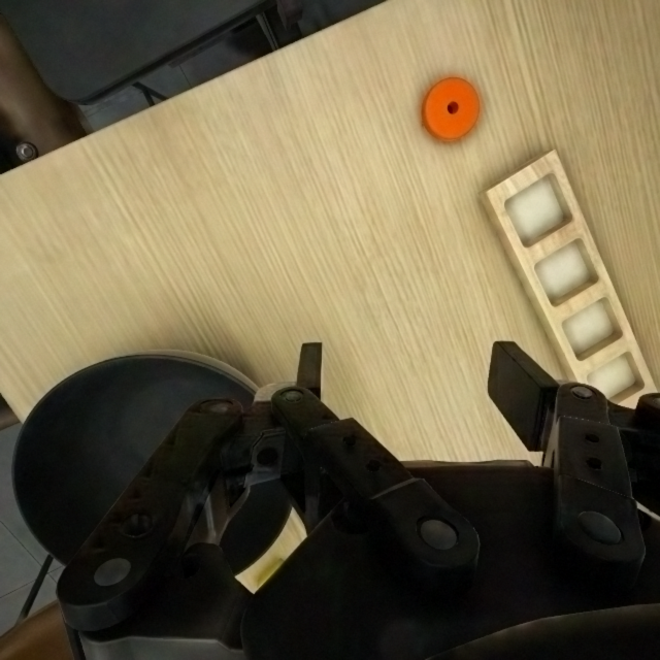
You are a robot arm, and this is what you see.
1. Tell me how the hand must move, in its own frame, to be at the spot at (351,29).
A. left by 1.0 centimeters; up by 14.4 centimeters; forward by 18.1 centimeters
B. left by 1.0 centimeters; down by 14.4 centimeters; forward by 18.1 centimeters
A
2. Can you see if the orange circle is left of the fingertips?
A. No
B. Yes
A
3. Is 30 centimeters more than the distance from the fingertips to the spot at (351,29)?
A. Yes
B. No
A
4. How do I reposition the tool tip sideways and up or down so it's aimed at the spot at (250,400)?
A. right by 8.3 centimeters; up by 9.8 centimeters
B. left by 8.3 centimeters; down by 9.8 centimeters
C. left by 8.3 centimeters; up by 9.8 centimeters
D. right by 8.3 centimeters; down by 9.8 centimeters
B
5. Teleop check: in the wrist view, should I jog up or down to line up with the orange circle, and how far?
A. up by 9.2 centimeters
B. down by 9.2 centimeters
A
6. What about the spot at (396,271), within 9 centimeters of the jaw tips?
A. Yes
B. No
B
